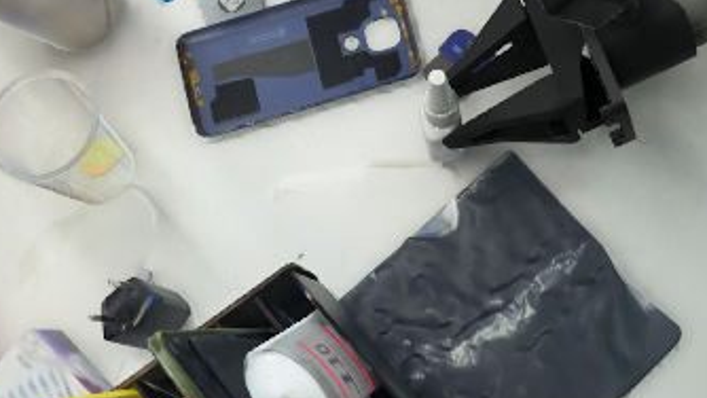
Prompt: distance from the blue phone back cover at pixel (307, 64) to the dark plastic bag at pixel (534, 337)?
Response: Approximately 23.8 centimetres

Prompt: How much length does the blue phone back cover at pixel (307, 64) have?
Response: Approximately 16.2 centimetres

